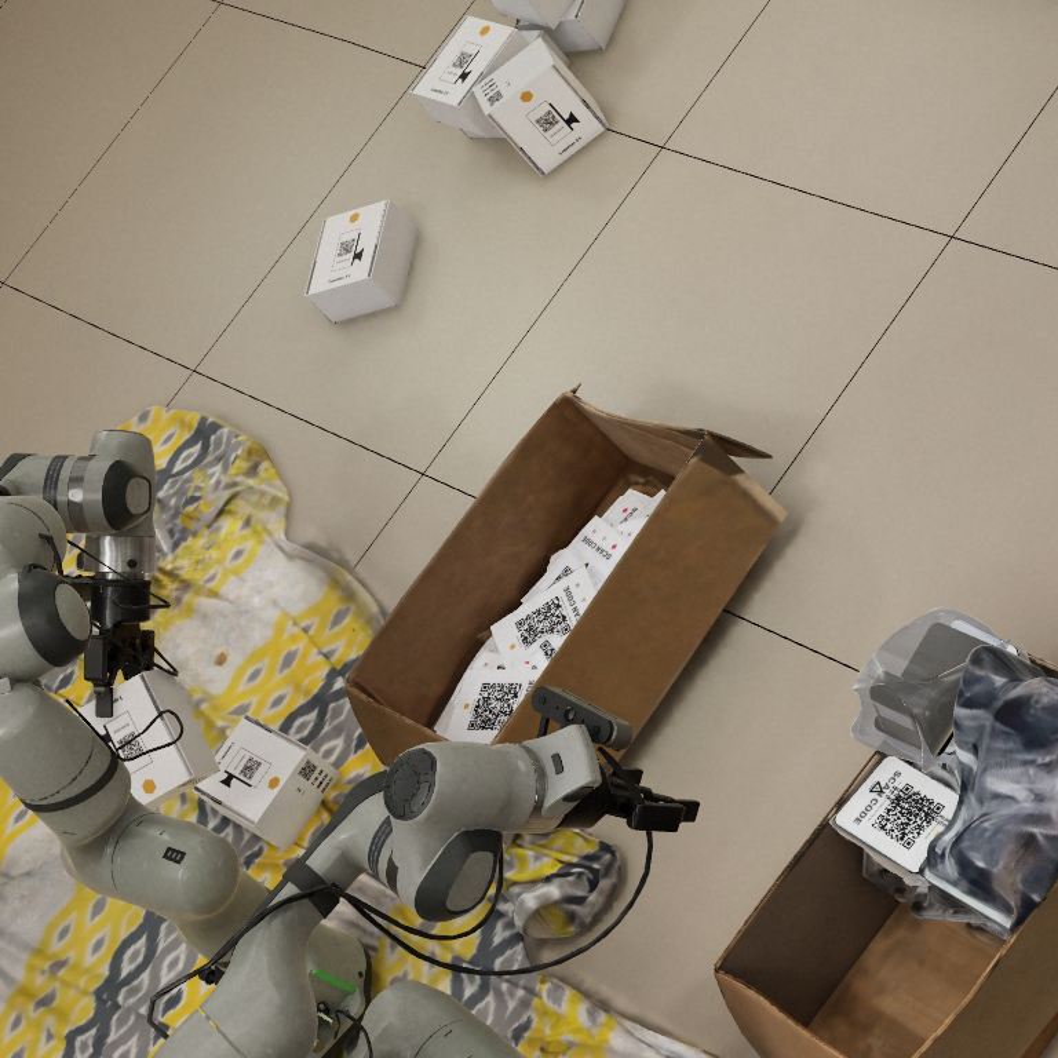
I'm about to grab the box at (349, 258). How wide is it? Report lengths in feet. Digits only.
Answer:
0.5
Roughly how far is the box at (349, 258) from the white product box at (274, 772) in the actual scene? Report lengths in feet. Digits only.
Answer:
2.9
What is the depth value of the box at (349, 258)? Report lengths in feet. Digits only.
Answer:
15.2
